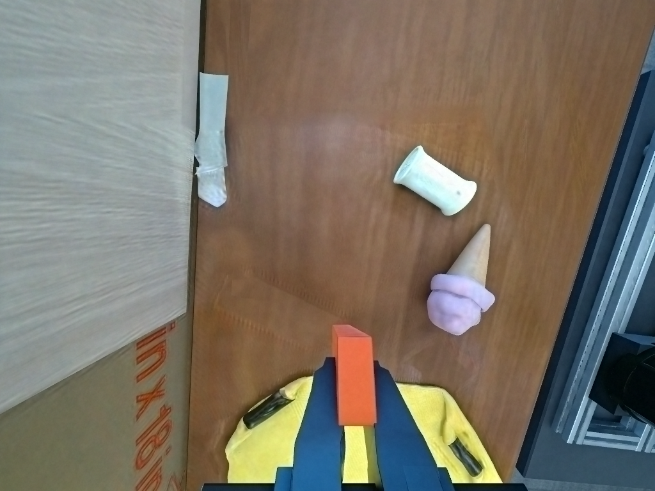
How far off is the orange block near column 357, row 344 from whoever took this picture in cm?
Around 7.8 centimetres
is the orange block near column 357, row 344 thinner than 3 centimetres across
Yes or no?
Yes
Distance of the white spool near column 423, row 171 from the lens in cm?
Around 14.4 centimetres
